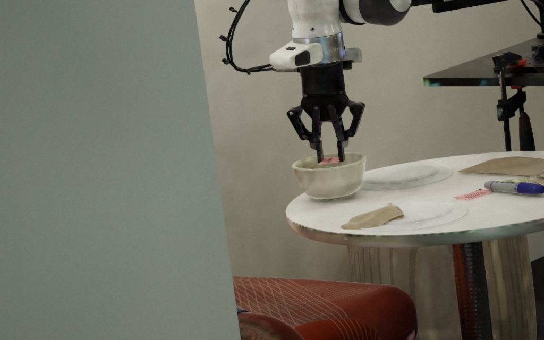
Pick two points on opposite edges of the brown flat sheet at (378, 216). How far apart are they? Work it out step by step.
True span ≈ 9.5 cm
Edges: (345, 229), (400, 208)
Span in the image = sqrt((400 - 345)^2 + (229 - 208)^2) = 59 px
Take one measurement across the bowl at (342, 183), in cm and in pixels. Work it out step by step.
True span ≈ 11.6 cm
Edges: (297, 180), (363, 173)
Span in the image = sqrt((363 - 297)^2 + (180 - 173)^2) = 66 px
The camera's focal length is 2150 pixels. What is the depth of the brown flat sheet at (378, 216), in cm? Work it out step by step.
Distance = focal length * true span / span in the image = 2150 * 9.5 / 59 = 346.2 cm
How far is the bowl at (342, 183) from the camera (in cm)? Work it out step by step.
Distance = focal length * true span / span in the image = 2150 * 11.6 / 66 = 377.9 cm
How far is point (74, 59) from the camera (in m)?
2.35
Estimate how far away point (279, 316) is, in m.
4.08
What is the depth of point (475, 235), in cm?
341.0
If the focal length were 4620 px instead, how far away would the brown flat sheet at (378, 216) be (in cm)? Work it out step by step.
Distance = focal length * true span / span in the image = 4620 * 9.5 / 59 = 743.9 cm
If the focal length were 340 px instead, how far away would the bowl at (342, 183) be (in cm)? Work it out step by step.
Distance = focal length * true span / span in the image = 340 * 11.6 / 66 = 59.8 cm
